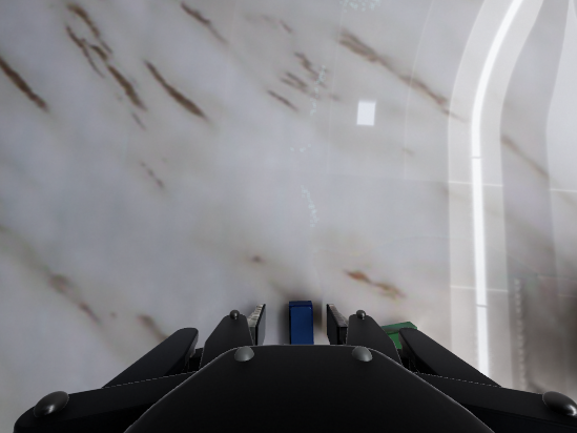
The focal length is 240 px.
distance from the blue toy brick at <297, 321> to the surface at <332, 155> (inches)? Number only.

4.7

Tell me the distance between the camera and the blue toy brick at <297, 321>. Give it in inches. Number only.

6.4

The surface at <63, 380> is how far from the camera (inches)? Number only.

6.9

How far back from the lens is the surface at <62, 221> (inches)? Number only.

7.1

